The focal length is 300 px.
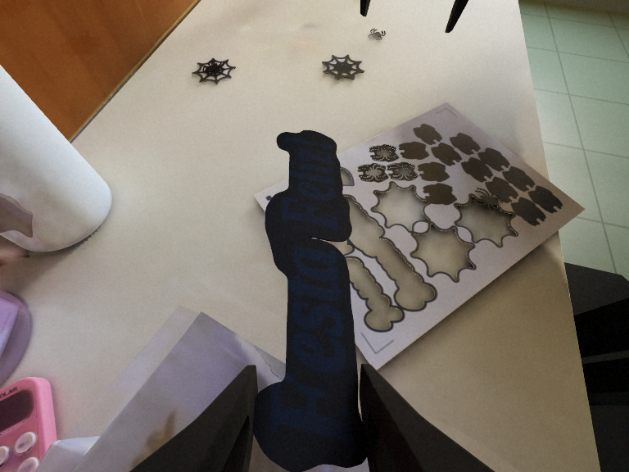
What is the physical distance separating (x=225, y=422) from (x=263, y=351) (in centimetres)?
7.6

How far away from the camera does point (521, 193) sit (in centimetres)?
33.7

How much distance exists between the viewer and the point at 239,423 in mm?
78

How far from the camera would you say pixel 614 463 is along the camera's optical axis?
61.9cm

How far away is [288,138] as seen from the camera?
157mm

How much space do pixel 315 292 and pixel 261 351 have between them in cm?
4.8

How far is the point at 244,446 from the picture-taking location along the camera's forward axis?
0.09m

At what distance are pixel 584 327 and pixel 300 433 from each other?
0.73 meters

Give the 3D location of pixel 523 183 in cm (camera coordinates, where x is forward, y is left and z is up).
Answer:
(34.4, -24.0, 6.0)

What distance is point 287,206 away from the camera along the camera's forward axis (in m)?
0.14

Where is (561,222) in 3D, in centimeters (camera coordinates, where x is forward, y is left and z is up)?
(31.9, -26.3, 1.4)

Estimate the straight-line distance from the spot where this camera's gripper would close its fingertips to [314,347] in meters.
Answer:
0.01

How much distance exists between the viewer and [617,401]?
1.763 ft

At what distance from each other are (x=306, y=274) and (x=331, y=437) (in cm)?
5.5

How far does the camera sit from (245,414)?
83 millimetres

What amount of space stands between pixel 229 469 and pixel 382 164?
326 mm

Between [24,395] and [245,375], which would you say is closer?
[245,375]

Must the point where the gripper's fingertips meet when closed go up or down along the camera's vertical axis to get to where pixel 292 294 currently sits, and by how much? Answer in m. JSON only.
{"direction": "up", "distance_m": 0.026}

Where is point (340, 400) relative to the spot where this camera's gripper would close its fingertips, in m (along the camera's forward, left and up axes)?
(-0.005, -0.010, -0.005)

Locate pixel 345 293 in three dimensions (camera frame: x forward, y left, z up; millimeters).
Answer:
(116, -12, -22)

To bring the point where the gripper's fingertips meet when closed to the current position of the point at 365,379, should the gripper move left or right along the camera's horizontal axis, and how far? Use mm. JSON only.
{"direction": "right", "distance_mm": 18}

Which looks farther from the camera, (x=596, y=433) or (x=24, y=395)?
(x=596, y=433)

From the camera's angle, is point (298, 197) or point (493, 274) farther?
point (493, 274)

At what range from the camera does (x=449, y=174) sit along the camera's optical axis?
0.35 metres

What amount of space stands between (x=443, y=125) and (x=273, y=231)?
34.7 cm

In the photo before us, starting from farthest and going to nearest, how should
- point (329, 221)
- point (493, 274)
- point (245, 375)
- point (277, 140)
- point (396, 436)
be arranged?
point (493, 274) > point (277, 140) > point (329, 221) > point (245, 375) > point (396, 436)

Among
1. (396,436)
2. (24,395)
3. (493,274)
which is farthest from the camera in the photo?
(493,274)
